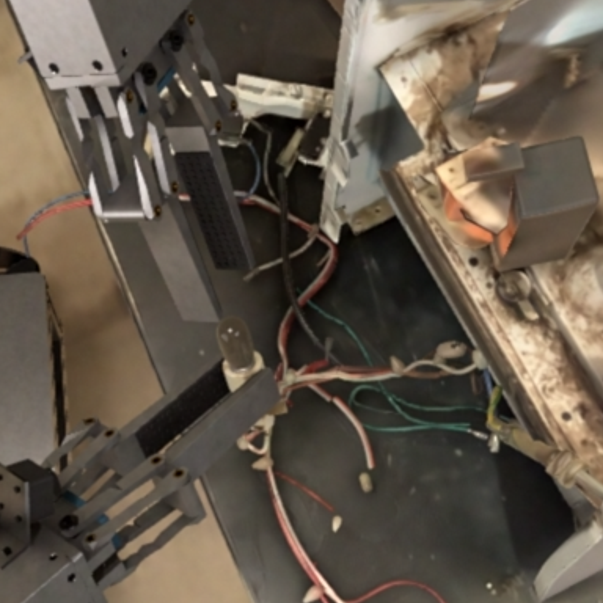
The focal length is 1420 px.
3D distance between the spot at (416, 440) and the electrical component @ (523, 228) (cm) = 27.9
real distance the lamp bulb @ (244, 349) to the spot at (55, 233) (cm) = 104.8
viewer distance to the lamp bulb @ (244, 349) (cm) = 75.0
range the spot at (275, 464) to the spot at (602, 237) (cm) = 26.9
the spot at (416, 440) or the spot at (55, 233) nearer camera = spot at (416, 440)
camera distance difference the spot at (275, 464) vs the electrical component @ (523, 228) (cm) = 24.3
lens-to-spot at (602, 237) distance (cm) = 69.5
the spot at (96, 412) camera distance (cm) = 168.4
